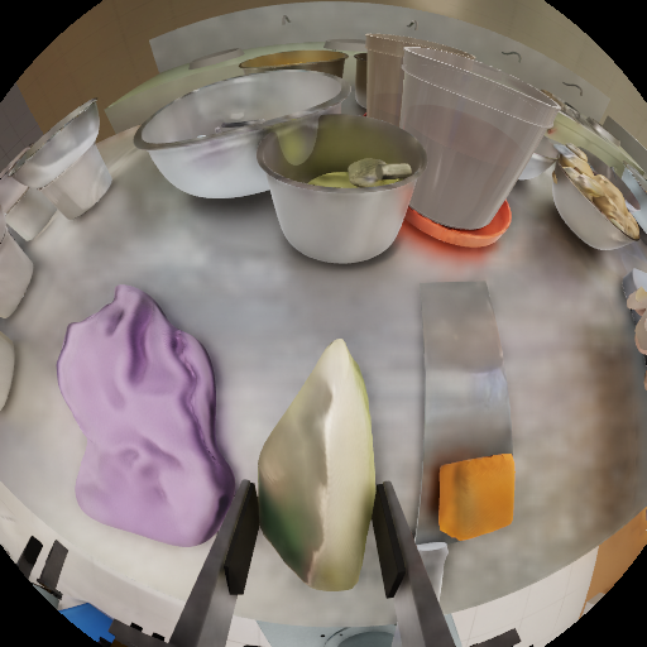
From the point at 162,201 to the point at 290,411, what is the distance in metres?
0.317

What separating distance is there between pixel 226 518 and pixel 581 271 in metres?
0.416

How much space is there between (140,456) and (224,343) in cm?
10.5

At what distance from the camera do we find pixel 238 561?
0.073m

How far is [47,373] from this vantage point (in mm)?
182

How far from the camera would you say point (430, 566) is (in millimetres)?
110

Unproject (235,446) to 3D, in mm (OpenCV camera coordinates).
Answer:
(-59, 83, 163)

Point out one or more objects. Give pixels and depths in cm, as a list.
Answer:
- purple cloth [138,461]: 13.4 cm
- small steel pot [356,214]: 16.6 cm
- orange lid [499,217]: 24.8 cm

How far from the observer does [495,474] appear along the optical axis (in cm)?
11.8

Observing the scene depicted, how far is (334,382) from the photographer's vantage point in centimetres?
11.3

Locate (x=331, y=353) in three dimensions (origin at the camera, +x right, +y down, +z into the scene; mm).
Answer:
(4, 13, 120)

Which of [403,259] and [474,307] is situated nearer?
[474,307]

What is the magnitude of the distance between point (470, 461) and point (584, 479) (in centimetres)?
16.2

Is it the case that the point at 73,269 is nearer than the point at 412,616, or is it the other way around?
the point at 412,616

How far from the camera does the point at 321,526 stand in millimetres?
81

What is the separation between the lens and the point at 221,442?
16.4 centimetres

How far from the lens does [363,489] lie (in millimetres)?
115
